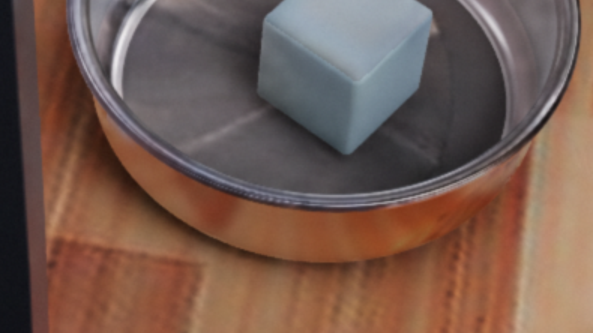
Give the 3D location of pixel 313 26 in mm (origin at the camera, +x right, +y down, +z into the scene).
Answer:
(3, -27, 394)

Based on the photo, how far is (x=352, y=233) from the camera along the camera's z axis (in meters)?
0.381

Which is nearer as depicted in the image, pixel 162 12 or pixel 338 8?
pixel 338 8

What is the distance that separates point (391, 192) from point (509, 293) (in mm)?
39

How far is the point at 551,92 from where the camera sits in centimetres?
38.5

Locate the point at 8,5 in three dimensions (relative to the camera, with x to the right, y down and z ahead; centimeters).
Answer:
(-2.4, -1.3, 16.8)

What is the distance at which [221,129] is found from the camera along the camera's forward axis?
41.0 centimetres

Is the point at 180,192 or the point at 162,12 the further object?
the point at 162,12

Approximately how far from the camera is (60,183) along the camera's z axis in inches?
15.79

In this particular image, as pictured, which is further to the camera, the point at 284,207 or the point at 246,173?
the point at 246,173

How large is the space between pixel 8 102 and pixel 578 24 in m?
0.232

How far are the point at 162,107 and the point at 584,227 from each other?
8.8 cm

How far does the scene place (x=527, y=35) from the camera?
42.3 cm

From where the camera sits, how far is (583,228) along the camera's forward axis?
40.4 centimetres

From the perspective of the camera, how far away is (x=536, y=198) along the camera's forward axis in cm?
40.7

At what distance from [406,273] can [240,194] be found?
0.044 m

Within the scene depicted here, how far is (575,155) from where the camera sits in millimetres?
414
